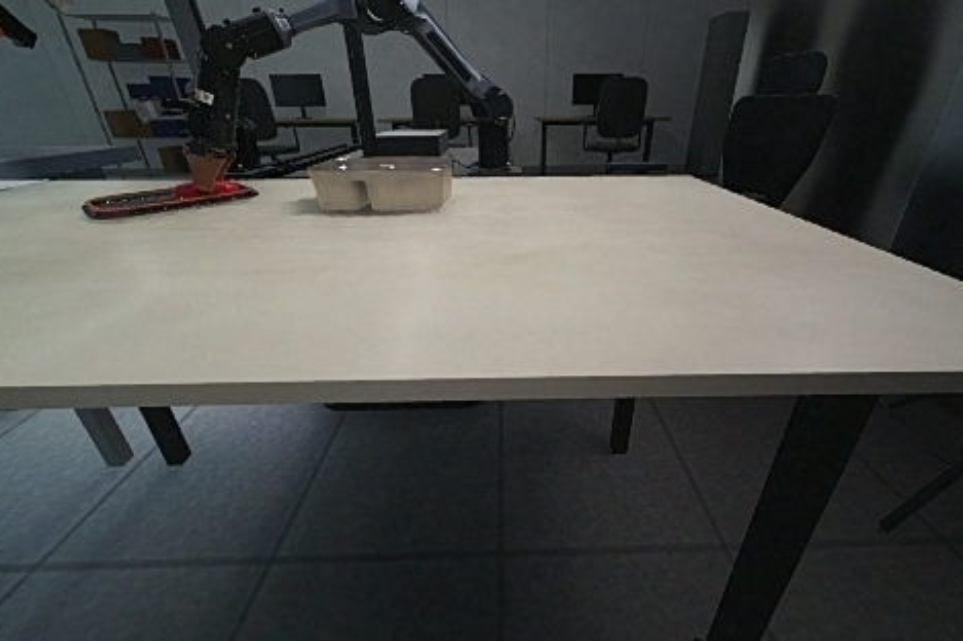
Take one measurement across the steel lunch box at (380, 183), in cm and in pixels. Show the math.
Actual size ≈ 20.9 cm
Edge pixels: (312, 183), (451, 183)
Apparent size = 451 - 312 = 139 px
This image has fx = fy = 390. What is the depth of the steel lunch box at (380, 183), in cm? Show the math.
Depth = focal length × actual size / apparent size = 390 × 20.9 / 139 = 58.6 cm
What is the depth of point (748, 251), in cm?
44.6
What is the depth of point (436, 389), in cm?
24.8
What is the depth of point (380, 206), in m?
0.605
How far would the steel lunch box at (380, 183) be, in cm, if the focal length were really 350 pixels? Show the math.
Depth = focal length × actual size / apparent size = 350 × 20.9 / 139 = 52.6 cm
